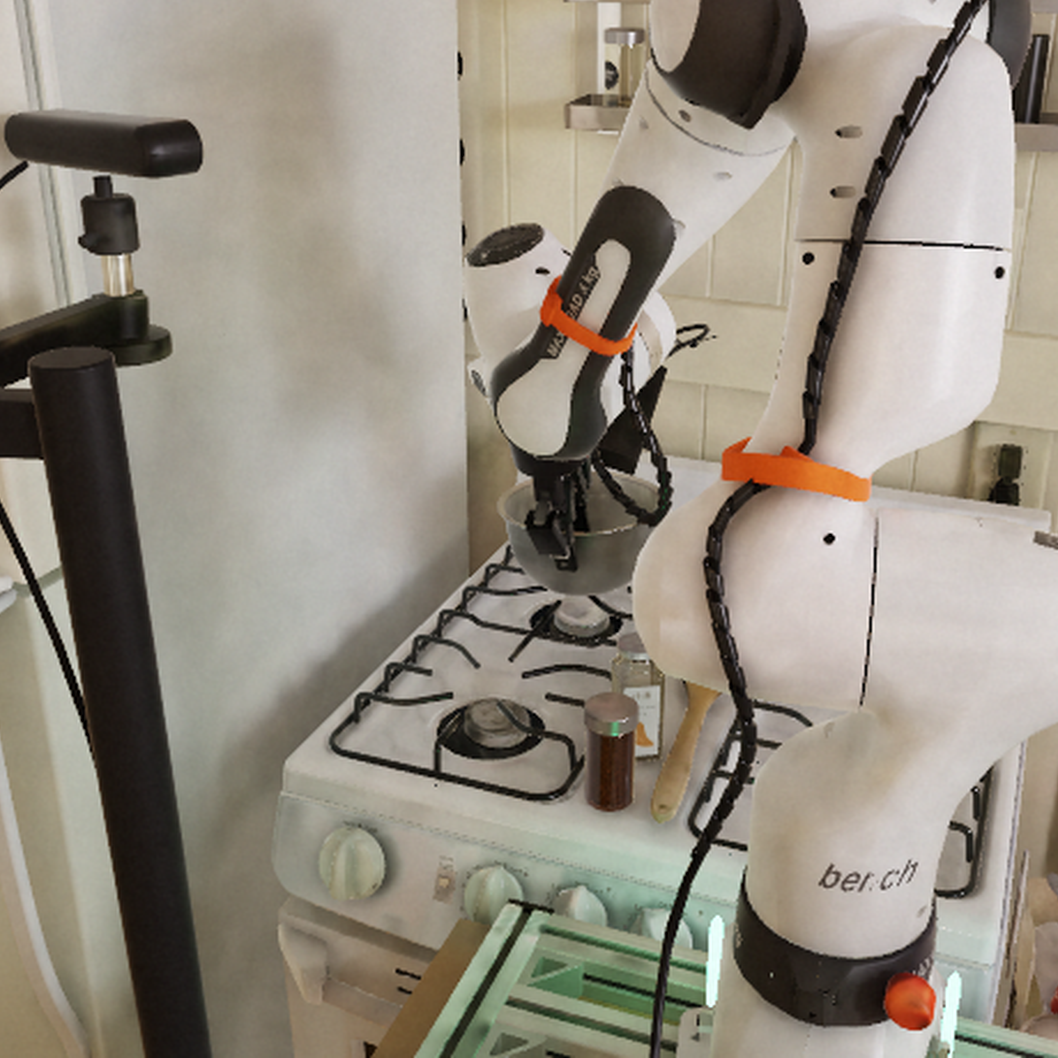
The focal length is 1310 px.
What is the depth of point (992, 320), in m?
0.65
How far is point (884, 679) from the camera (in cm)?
67.2
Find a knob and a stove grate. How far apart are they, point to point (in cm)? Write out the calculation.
Knob: at (343, 854), depth ≈ 109.3 cm
Stove grate: at (341, 753), depth ≈ 116.3 cm
Offset across the image ≈ 7.3 cm
Depth offset = 116.3 − 109.3 = 7.0 cm
Total distance = √(offset across the image² + depth offset²) = √(7.3² + 7.0²) = 10.1 cm
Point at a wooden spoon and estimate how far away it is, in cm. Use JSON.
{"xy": [679, 762], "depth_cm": 112.7}
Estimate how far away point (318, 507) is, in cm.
130.5
